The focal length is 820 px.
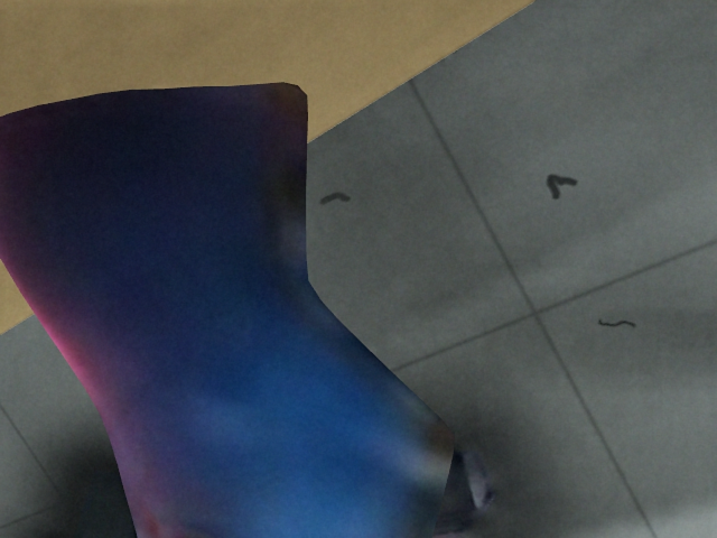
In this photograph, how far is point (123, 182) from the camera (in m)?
0.108

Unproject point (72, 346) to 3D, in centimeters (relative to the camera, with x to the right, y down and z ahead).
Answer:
(-4.1, 1.1, 11.7)

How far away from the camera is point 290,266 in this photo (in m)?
0.121

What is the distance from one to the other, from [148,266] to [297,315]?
23 millimetres

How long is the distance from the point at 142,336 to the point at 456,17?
278mm

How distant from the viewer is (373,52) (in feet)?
1.224

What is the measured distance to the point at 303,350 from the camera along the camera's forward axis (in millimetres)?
122

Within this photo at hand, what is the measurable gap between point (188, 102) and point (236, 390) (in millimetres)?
42

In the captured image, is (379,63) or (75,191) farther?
(379,63)

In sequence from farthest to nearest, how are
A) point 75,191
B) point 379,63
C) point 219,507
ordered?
point 379,63, point 219,507, point 75,191

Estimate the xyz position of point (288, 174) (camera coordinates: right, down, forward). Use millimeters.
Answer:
(-10, -14, 119)

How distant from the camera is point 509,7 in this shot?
349 millimetres

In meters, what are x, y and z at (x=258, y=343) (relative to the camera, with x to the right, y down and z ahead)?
(-0.015, 0.011, 0.120)

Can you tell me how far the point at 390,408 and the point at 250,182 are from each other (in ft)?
0.135

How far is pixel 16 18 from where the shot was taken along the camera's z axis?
42.4cm

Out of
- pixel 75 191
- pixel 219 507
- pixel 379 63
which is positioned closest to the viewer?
pixel 75 191

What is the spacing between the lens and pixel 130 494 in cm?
13.1

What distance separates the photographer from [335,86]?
384 mm

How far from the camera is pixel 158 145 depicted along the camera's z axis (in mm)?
109

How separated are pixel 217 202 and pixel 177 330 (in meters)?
0.019

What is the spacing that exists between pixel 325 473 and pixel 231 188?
0.045m

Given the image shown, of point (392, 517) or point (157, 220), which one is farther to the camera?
point (392, 517)

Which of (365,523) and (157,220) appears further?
(365,523)
